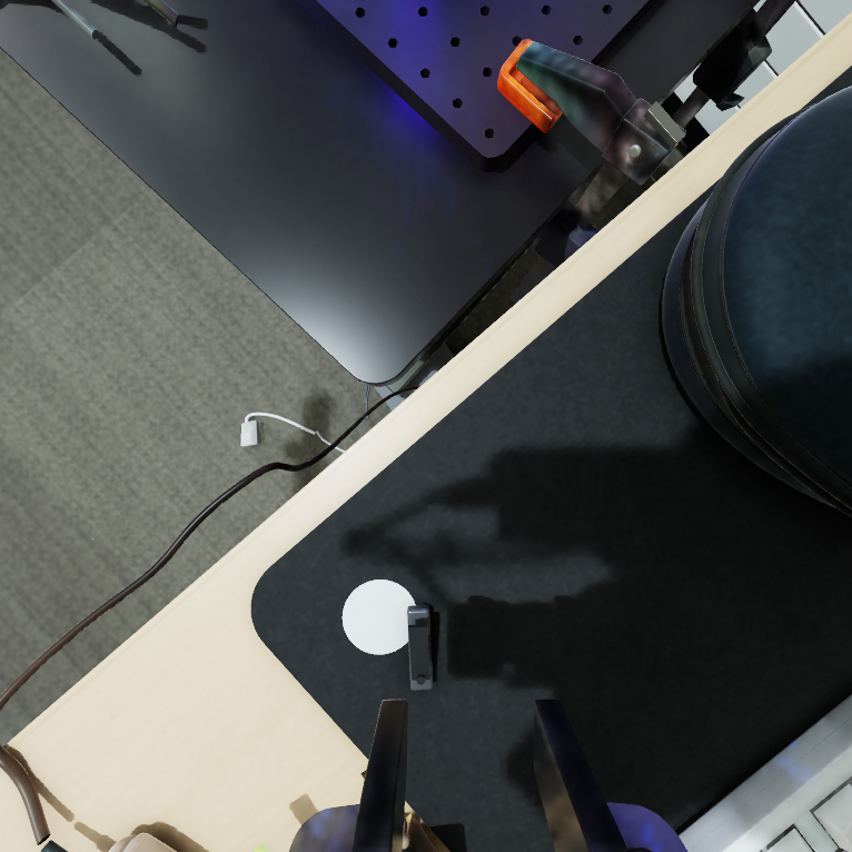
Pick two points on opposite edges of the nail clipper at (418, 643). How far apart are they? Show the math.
Real size ~ 4.0 cm
Endpoints: (417, 605), (421, 689)
Size in the image = sqrt((421 - 417)**2 + (689 - 605)**2) = 84 px
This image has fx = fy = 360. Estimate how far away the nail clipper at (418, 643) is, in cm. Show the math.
Depth = focal length * real size / size in the image = 360 * 4.0 / 84 = 17.1 cm
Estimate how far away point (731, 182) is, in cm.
15.0
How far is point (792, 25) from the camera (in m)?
0.61
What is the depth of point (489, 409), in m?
0.19
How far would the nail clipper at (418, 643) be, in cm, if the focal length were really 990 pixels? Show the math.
Depth = focal length * real size / size in the image = 990 * 4.0 / 84 = 47.1 cm
